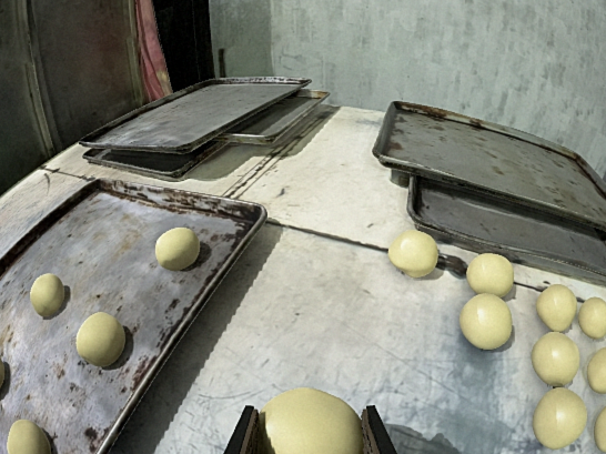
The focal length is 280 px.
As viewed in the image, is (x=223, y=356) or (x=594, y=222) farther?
(x=594, y=222)

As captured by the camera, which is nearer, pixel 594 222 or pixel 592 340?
pixel 592 340

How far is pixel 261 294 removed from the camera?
11.47 inches

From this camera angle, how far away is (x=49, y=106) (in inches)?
26.54

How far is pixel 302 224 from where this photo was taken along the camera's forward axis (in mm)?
383

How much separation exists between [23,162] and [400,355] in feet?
4.088

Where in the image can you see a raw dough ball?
[311,447]

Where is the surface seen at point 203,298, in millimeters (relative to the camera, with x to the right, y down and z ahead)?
(-96, 67, 249)

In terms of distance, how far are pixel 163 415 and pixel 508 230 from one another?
1.649 ft

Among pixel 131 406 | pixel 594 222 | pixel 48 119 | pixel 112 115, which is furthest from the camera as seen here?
pixel 112 115

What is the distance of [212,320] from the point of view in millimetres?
265

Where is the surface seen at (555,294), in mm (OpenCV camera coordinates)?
(292, 74, 221)

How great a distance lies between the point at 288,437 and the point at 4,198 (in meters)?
1.076

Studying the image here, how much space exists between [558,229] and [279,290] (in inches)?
19.38

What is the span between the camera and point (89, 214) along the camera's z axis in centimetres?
42.3

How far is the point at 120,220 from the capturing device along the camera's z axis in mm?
404

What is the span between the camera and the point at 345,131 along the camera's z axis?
0.670m

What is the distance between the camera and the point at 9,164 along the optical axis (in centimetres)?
57.8
